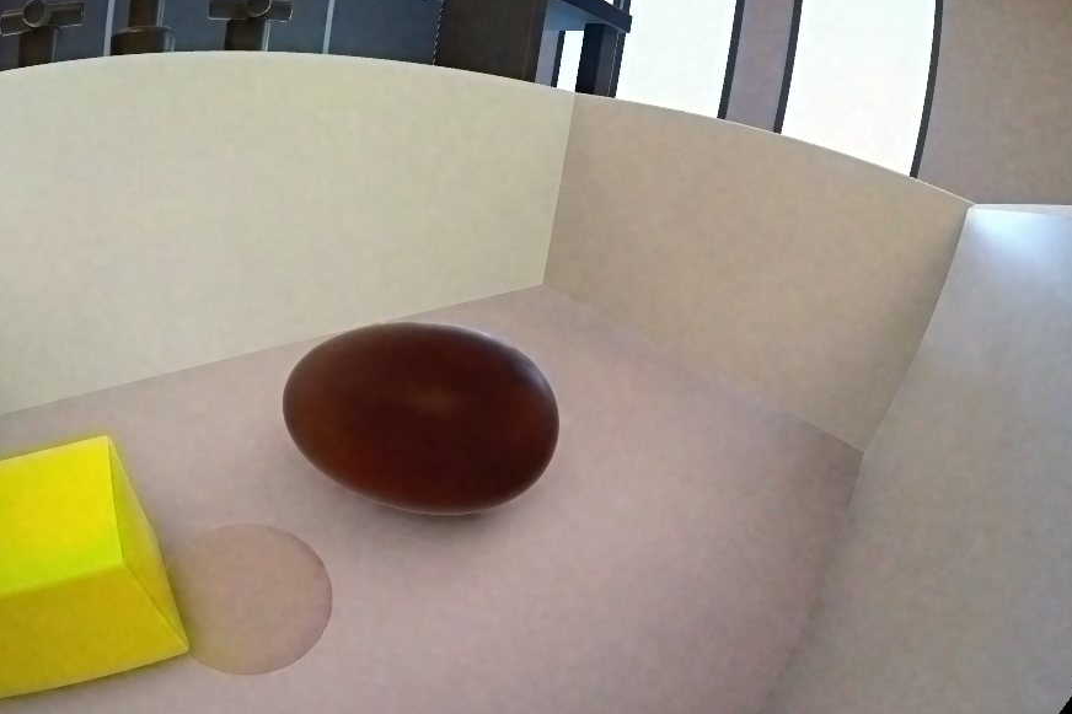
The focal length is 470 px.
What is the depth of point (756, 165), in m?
0.143
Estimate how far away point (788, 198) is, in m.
0.137
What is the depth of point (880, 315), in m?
0.120
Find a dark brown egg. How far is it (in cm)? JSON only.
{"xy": [457, 454], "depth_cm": 7.4}
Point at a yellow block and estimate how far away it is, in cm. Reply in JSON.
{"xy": [52, 569], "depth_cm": 3.3}
